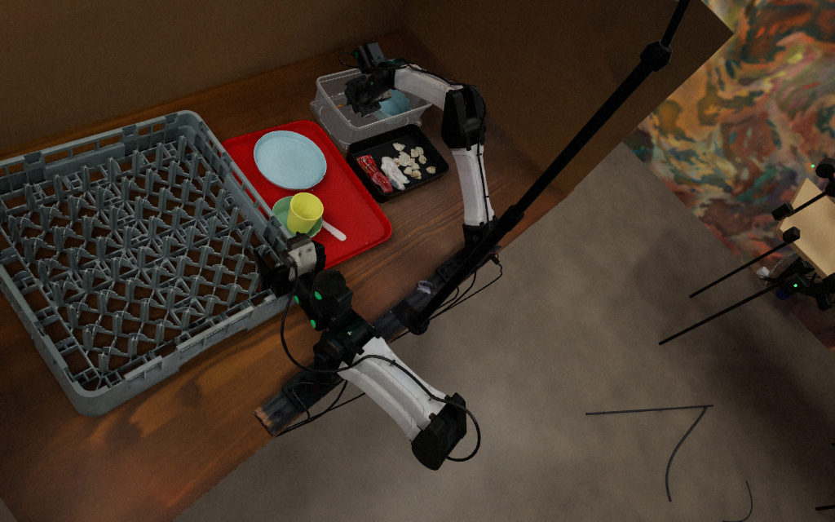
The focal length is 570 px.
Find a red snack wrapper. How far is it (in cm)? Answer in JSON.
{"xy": [384, 182], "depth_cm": 153.3}
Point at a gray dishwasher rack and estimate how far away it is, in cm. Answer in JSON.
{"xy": [131, 385], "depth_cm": 100.3}
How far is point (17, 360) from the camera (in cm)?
99.9
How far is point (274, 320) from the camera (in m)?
1.233
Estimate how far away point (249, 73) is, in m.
1.550
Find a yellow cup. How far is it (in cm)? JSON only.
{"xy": [301, 215], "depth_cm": 137.7}
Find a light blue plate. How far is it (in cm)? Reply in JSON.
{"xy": [279, 150], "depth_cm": 145.7}
